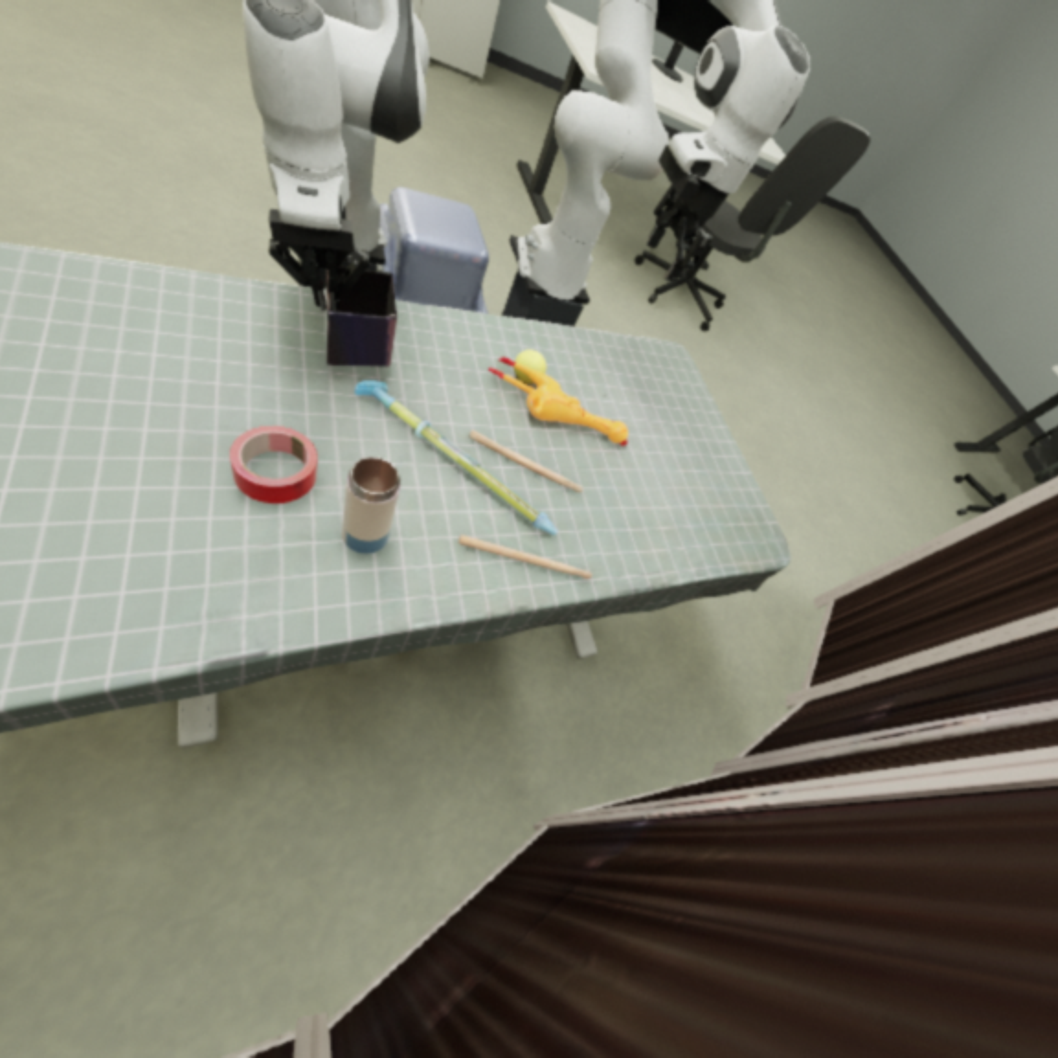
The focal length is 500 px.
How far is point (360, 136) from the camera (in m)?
0.858
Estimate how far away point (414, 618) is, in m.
0.714
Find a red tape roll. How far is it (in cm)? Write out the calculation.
Location: (267, 495)
Opposite edges: (273, 426), (273, 502)
Span in the image = 502 - 426 = 76 px
Real span ≈ 11.3 cm
Depth = focal length · real span / span in the image = 500 · 11.3 / 76 = 74.3 cm
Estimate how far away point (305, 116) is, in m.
0.538
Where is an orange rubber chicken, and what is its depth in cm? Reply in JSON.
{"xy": [557, 403], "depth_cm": 97.7}
